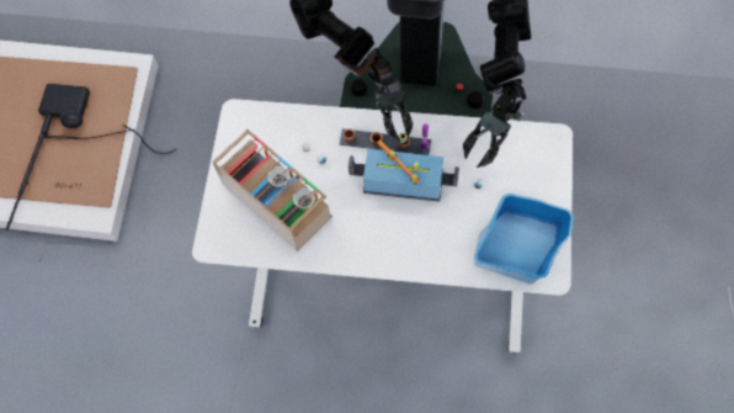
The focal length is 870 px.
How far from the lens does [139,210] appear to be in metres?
3.705

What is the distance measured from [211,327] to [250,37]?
1.374m

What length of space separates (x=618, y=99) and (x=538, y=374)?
4.219 feet

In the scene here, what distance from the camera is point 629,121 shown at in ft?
12.403

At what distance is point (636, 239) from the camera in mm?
3570

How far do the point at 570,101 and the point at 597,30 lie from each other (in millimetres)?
404

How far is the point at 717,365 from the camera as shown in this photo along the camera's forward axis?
336.0 cm

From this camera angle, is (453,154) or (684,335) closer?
(453,154)

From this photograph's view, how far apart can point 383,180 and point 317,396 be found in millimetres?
1061

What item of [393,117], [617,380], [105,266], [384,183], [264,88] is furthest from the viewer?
[264,88]

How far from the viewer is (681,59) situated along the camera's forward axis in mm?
3890

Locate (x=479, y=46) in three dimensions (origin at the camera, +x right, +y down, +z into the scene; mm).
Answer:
(514, -731, 3958)

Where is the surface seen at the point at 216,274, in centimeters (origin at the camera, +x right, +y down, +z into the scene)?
(-61.9, 27.8, 358.0)

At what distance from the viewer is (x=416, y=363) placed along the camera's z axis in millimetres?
3408

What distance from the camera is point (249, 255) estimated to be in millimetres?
2765

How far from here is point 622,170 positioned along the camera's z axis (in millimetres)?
3691

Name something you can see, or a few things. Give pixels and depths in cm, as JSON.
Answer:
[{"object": "white box", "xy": [89, 227], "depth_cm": 357.9}, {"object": "black square block", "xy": [70, 102], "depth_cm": 374.4}, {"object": "blue bin", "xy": [525, 223], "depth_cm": 276.3}, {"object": "blue rectangular box", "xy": [397, 185], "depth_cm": 274.8}, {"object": "rack", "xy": [245, 181], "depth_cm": 275.0}, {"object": "brown board", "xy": [97, 167], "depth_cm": 367.4}]

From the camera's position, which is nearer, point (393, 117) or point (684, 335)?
point (393, 117)
